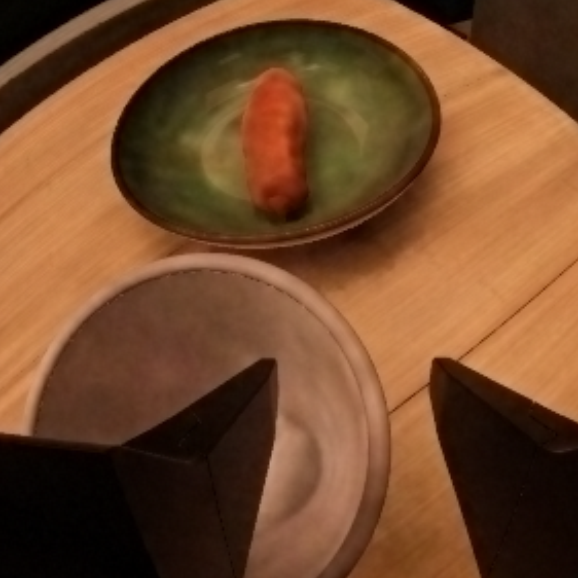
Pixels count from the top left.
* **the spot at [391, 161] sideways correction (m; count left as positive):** -0.033
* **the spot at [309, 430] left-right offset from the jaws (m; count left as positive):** 0.015
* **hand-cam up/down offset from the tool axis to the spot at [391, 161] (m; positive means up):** 0.053
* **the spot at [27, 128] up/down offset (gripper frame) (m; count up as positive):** 0.114
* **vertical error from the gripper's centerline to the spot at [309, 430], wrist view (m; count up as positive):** -0.068
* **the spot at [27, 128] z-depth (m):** 0.331
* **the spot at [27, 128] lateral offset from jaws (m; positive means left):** 0.309
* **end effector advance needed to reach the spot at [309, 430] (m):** 0.069
